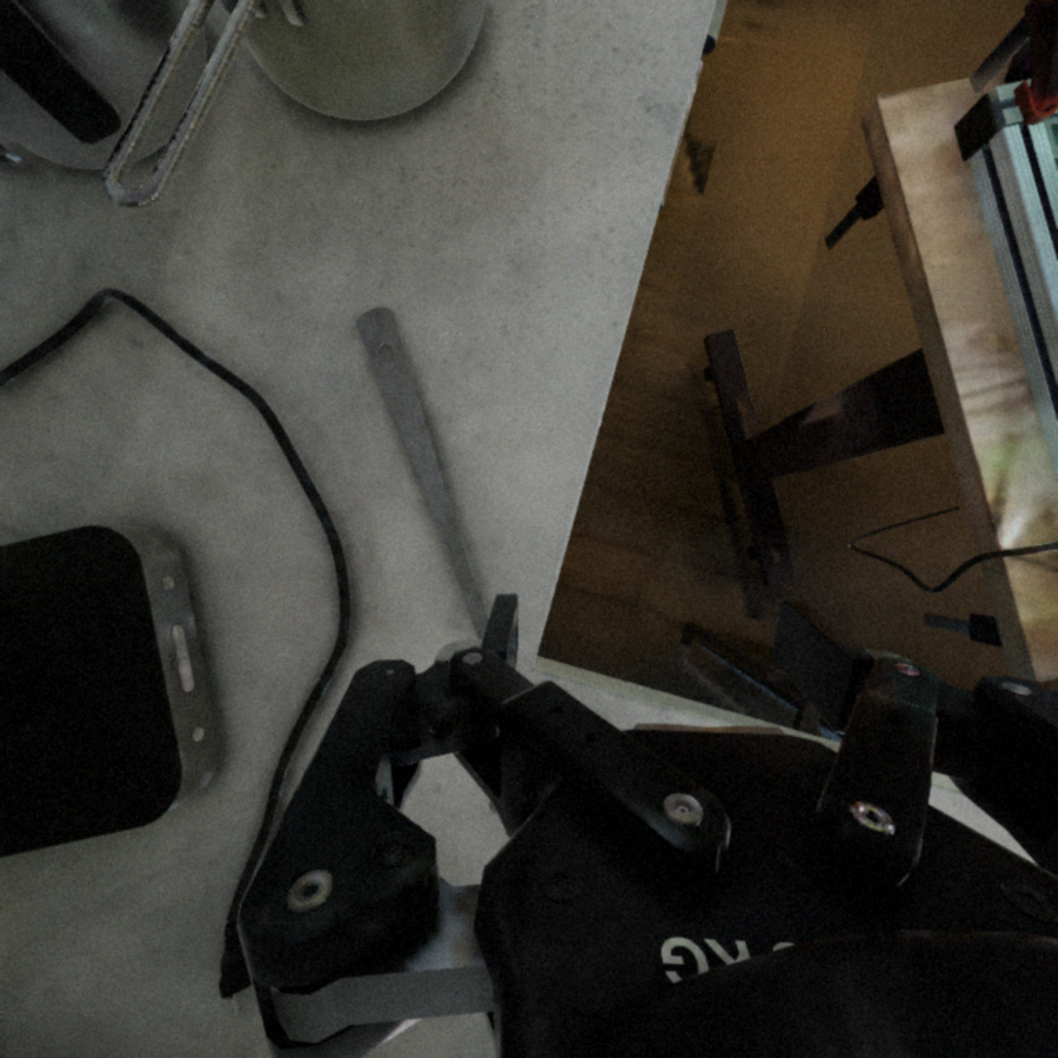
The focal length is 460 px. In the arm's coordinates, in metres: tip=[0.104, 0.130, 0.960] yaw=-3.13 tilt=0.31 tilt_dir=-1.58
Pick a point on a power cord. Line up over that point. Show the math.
Power cord: at (229, 970)
Spot straight below the gripper: (556, 550)
Offset right in the picture ≈ -0.215 m
Offset up in the picture ≈ -0.231 m
Picture right, in the arm's axes = (cos(yaw), sin(yaw)) = (cos(-3.13), sin(-3.13)) = (-1.000, -0.012)
Picture up, in the arm's axes = (-sin(yaw), cos(yaw)) = (0.012, -1.000)
Move = offset right × picture right + offset up × picture up = -0.215 × (-1.000, -0.012) + (-0.231) × (0.012, -1.000) = (0.212, 0.234) m
Goal = tip + move = (0.104, 0.130) + (0.212, 0.234) = (0.316, 0.364) m
Length of the move = √(0.212² + 0.234²) = 0.316 m
Already lined up (within 0.02 m)? 0.316 ≥ 0.02, so no
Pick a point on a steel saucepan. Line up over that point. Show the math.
Steel saucepan: at (398, 76)
Spot straight below the gripper: (556, 550)
Offset right in the picture ≈ -0.124 m
Offset up in the picture ≈ 0.295 m
Picture right, in the arm's axes = (cos(yaw), sin(yaw)) = (cos(-3.13), sin(-3.13)) = (-1.000, -0.012)
Picture up, in the arm's axes = (-sin(yaw), cos(yaw)) = (0.012, -1.000)
Move = offset right × picture right + offset up × picture up = -0.124 × (-1.000, -0.012) + 0.295 × (0.012, -1.000) = (0.128, -0.294) m
Goal = tip + move = (0.104, 0.130) + (0.128, -0.294) = (0.232, -0.164) m
Length of the move = √(0.128² + (-0.294)²) = 0.321 m
Already lined up (within 0.02 m)? 0.321 ≥ 0.02, so no
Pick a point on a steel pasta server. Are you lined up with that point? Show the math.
Steel pasta server: at (374, 331)
Spot straight below the gripper: (556, 550)
Offset right in the picture ≈ -0.146 m
Offset up in the picture ≈ 0.158 m
Picture right, in the arm's axes = (cos(yaw), sin(yaw)) = (cos(-3.13), sin(-3.13)) = (-1.000, -0.012)
Picture up, in the arm's axes = (-sin(yaw), cos(yaw)) = (0.012, -1.000)
Move = offset right × picture right + offset up × picture up = -0.146 × (-1.000, -0.012) + 0.158 × (0.012, -1.000) = (0.148, -0.156) m
Goal = tip + move = (0.104, 0.130) + (0.148, -0.156) = (0.252, -0.026) m
Length of the move = √(0.148² + (-0.156)²) = 0.215 m
Lined up (within 0.02 m)? 0.215 ≥ 0.02, so no
